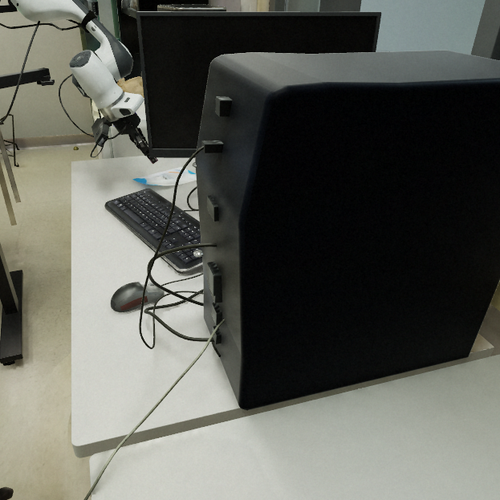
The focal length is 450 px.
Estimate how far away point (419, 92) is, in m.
0.506
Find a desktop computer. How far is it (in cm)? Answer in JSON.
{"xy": [376, 161], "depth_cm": 53.7}
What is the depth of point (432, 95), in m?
0.513
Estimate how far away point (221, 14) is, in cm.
101.4
